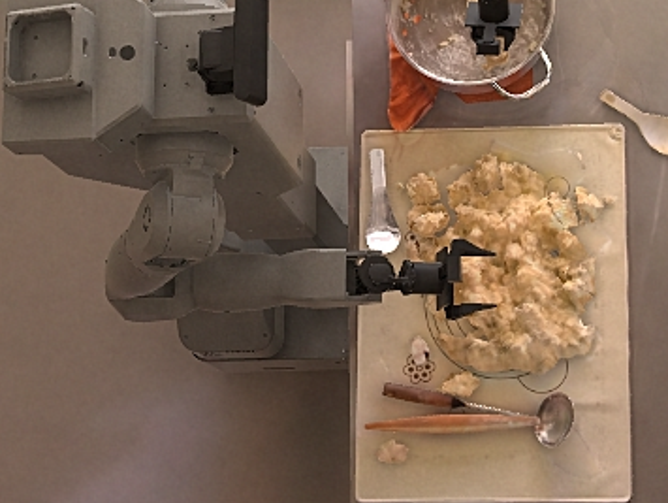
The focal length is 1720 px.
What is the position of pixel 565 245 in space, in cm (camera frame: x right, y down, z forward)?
(42.6, -1.0, 316.7)

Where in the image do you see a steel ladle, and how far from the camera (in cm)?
(559, 428), 311.3 cm

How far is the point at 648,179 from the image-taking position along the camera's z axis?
3197 mm

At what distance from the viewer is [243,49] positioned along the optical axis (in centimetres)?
253.4

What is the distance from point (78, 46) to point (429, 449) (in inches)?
41.90

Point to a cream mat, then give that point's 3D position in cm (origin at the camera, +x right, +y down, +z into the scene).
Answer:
(486, 477), at (27.6, 40.8, 313.5)

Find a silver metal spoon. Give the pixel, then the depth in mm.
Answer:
(388, 232), 3249 mm

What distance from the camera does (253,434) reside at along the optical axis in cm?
419.2

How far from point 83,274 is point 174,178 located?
1.723m

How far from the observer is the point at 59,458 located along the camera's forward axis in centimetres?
425.8

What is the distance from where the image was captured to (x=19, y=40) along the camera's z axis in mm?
2615

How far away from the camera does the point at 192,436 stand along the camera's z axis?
4215 mm

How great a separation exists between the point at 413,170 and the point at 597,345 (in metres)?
0.480

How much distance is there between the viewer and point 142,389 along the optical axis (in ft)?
13.974

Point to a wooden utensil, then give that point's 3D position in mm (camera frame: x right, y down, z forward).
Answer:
(486, 421), at (275, 305, 3123)

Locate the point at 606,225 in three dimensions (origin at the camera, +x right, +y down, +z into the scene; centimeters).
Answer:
(50.6, -4.9, 319.1)

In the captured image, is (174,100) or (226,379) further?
(226,379)

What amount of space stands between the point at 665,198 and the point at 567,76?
30.1 cm

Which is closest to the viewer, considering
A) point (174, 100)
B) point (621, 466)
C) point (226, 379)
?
point (174, 100)

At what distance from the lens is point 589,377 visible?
10.302ft
